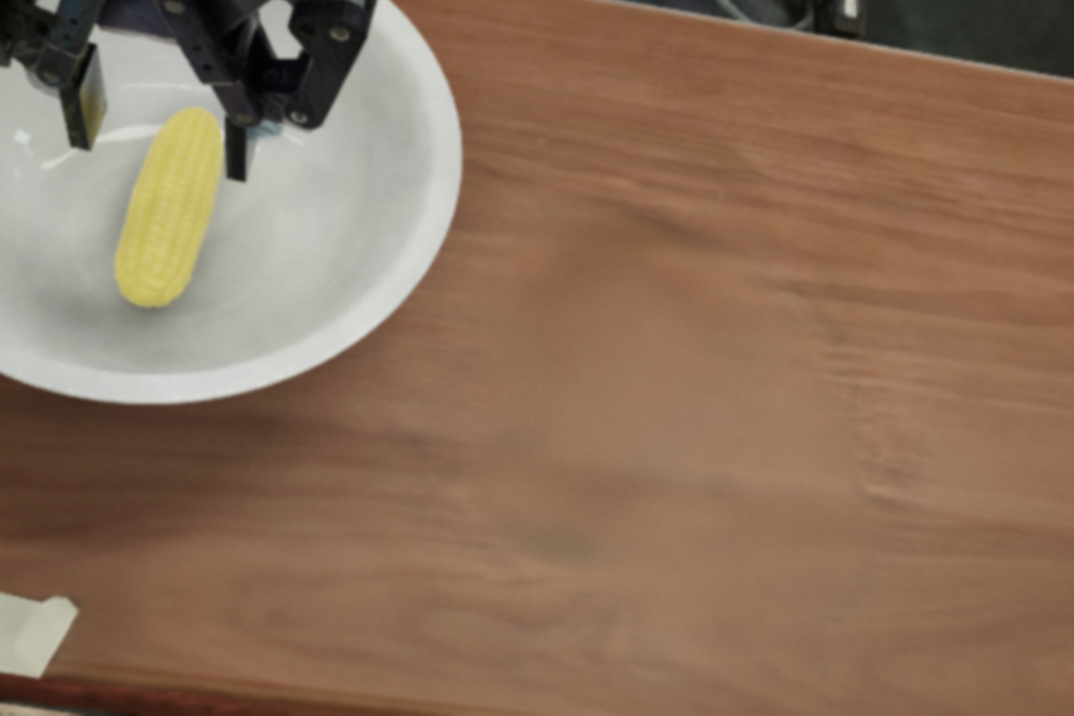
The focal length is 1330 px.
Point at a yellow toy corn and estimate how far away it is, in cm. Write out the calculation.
Pixel: (174, 213)
Opposite edges: (133, 195), (210, 218)
Apparent span = sqrt((210 - 133)^2 + (218 - 195)^2) = 80 px
Real span: about 3.0 cm
Depth = focal length * real span / apparent span = 1330 * 3.0 / 80 = 49.9 cm
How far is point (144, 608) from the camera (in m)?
0.457
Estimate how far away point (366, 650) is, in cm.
46.2
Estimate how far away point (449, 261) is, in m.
0.547
